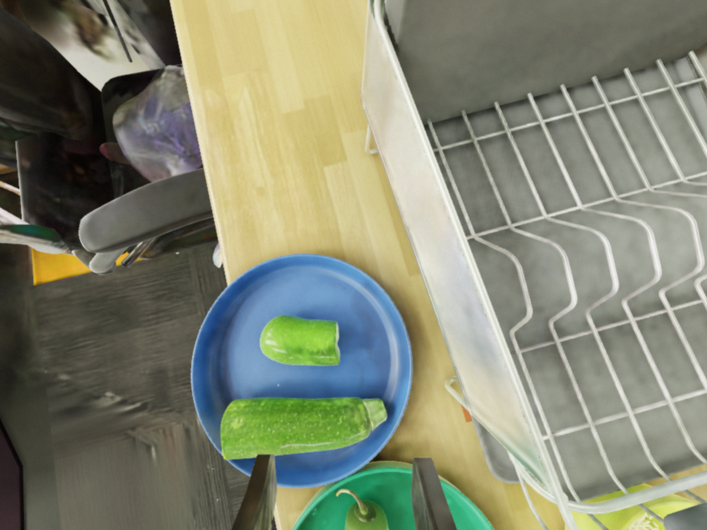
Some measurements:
Question: So which is further, the grey dish rack near x=482, y=350 or the zucchini near x=313, y=433?
Answer: the zucchini

Question: Compute the depth of the spot at x=663, y=43 in camera coordinates.
Answer: 0.206 m

Question: Report the depth value at the spot at x=416, y=143.
Answer: 0.130 m

Question: What's the distance from my viewpoint to the spot at x=564, y=448?
Answer: 0.206 m

Question: I want to know how far the spot at x=631, y=335 is from the camera.
Answer: 0.219 m

Question: does the spot at x=376, y=195 sit further than 0.5 m away from the lens
Answer: no

Question: Tell me how far into the scene the spot at x=607, y=54 sits, measured from the camera.
Answer: 0.199 m

